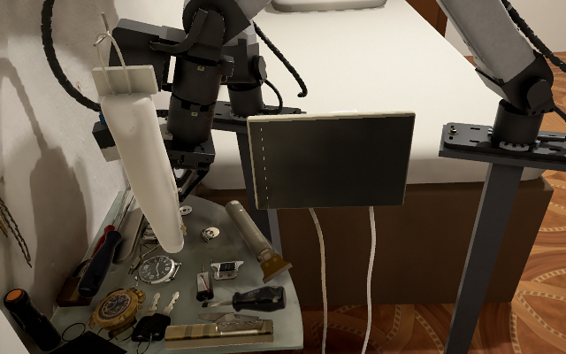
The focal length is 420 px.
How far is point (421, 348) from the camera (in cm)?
119.5
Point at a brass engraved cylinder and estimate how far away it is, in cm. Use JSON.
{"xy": [179, 334], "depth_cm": 41.5}
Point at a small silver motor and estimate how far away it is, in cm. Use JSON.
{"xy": [204, 288], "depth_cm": 47.5}
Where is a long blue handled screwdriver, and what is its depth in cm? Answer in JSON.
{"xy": [98, 260], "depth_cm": 49.9}
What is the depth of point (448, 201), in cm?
108.7
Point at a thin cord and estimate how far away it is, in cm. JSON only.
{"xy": [368, 283], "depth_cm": 38.5}
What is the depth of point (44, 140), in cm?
47.8
